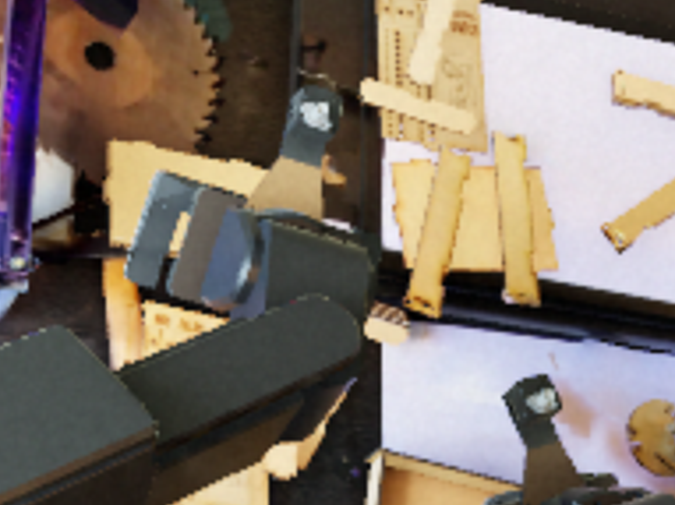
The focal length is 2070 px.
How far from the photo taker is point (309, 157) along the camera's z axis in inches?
47.19

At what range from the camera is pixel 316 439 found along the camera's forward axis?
1.397 meters

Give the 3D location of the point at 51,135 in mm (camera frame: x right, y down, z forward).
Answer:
(-192, -78, 1397)

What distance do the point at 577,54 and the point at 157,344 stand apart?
0.419m

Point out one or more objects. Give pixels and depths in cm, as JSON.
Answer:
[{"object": "black tray", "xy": [323, 37], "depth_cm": 150.2}]

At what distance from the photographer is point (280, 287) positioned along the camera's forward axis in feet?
3.542

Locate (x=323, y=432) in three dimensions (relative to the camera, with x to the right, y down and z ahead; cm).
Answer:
(-0.9, 12.1, 140.1)

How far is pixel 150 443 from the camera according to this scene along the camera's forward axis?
94.8 cm

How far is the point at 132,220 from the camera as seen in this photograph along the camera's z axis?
4.551 feet

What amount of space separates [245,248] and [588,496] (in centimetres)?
29.6

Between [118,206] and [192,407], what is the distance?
0.410 metres

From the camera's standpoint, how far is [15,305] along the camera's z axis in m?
1.359

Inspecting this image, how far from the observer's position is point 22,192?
4.282ft

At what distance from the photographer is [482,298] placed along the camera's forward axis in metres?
1.469
